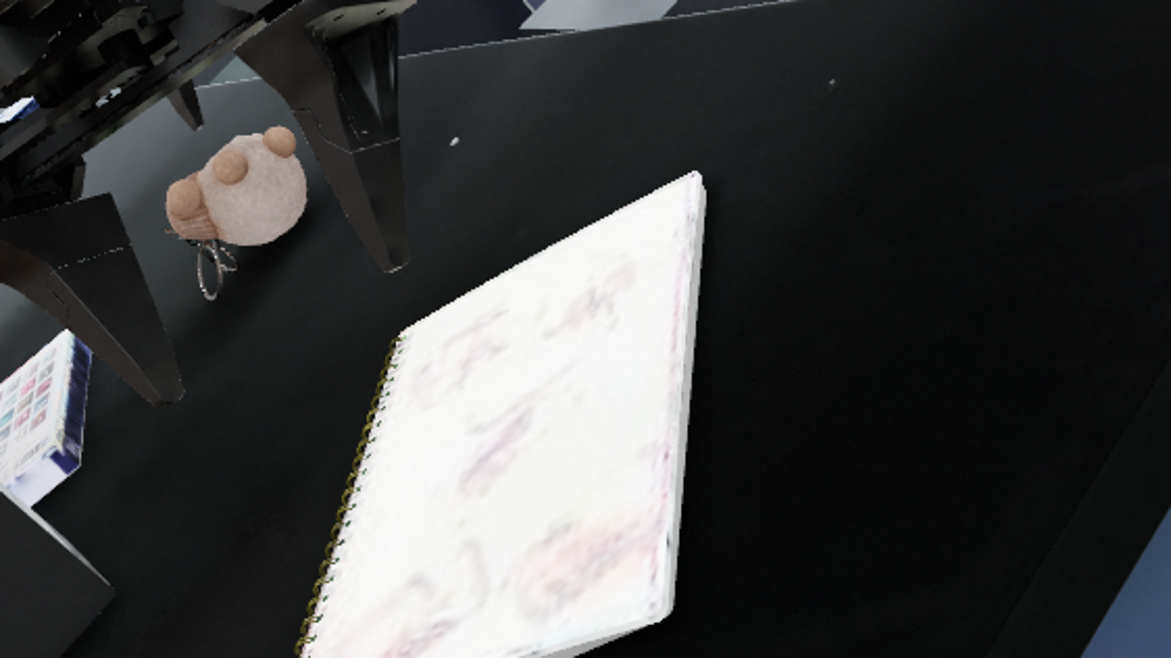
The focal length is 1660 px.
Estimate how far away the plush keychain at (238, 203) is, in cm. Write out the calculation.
Physical size ≈ 5.2 cm
Endpoints: (204, 167), (272, 239)
Size in pixels = √((272 − 204)² + (239 − 167)²) = 99 px
Depth = focal length × physical size / size in pixels = 1660 × 5.2 / 99 = 87.2 cm
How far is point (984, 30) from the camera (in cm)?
56.9
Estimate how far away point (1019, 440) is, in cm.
40.7
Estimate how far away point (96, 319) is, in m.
0.486
